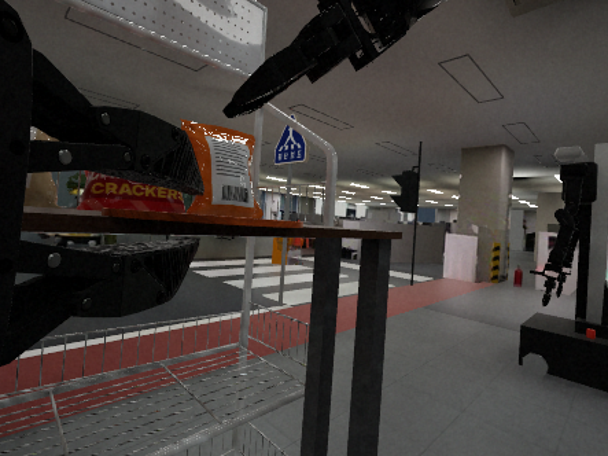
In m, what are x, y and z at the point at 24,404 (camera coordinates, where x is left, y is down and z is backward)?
(1.227, 0.781, -1.587)

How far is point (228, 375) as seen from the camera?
6.248 ft

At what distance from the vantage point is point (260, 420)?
149.5cm

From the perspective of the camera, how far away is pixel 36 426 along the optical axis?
1436 millimetres

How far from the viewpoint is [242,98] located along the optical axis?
0.323 m

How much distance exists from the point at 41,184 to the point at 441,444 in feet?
5.348

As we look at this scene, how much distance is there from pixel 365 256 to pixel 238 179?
1.083 feet

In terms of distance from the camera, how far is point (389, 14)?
1.327ft

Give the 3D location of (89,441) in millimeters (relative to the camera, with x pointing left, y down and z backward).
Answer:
(805, 818, -1352)

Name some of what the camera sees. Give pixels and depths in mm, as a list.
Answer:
- brown table (364, 366): 429 mm

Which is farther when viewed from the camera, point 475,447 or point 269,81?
point 475,447

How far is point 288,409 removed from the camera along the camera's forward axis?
62.31 inches

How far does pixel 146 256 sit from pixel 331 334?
409 mm

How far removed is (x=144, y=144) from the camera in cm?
12.9

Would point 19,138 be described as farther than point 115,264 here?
No

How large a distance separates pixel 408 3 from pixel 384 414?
5.559ft

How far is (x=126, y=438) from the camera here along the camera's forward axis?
1369 millimetres

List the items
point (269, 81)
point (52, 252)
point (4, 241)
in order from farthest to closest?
point (269, 81) > point (52, 252) > point (4, 241)
